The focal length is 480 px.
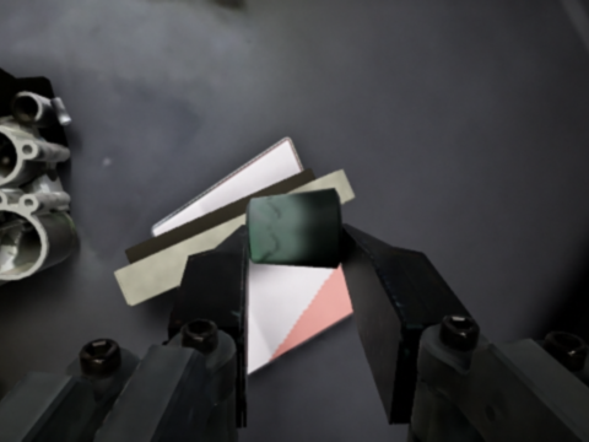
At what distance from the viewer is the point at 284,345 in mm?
241

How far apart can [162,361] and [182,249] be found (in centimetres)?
15.3

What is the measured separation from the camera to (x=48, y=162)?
23.2 centimetres

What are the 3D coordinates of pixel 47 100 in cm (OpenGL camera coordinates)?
(-12.0, 5.9, -22.8)

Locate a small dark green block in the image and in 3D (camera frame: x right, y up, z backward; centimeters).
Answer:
(274, 232), at (-0.5, -0.3, -12.5)

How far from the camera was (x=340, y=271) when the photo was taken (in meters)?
0.240

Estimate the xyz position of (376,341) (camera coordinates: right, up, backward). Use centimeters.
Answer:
(1.5, -2.3, -9.3)

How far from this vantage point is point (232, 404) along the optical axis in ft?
0.228

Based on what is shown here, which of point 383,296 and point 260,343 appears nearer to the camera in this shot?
point 383,296

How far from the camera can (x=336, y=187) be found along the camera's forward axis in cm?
20.7

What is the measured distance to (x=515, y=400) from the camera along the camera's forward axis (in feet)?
0.179

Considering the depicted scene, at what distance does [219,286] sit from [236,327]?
0.043 feet

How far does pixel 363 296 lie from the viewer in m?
0.103

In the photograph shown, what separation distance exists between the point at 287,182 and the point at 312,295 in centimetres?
5.8

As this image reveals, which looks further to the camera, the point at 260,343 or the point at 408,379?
the point at 260,343

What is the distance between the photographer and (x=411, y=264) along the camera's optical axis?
96 millimetres

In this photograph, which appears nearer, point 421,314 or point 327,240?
point 421,314

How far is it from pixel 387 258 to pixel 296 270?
0.465 feet
